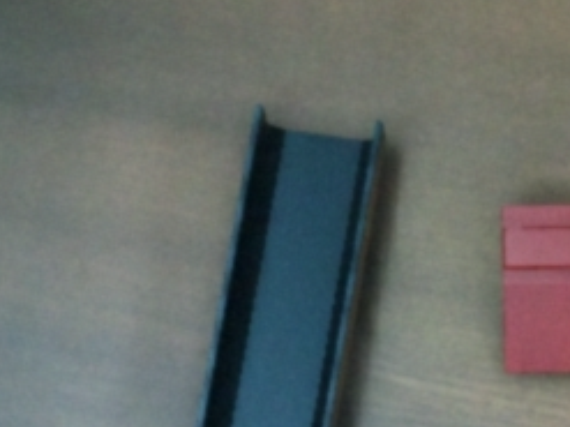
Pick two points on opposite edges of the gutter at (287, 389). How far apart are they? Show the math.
True size ≈ 5.9 cm
Edges: (205, 375), (341, 399)
Apparent size = √((341 − 205)² + (399 − 375)²) = 138 px
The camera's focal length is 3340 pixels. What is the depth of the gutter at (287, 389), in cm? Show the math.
Distance from the camera = focal length × true size / apparent size = 3340 × 5.9 / 138 = 142.8 cm
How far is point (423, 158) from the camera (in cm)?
147.8
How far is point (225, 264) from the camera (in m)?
1.466
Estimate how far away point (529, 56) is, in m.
1.490
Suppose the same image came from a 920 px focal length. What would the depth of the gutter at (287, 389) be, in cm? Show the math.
Distance from the camera = focal length × true size / apparent size = 920 × 5.9 / 138 = 39.3 cm
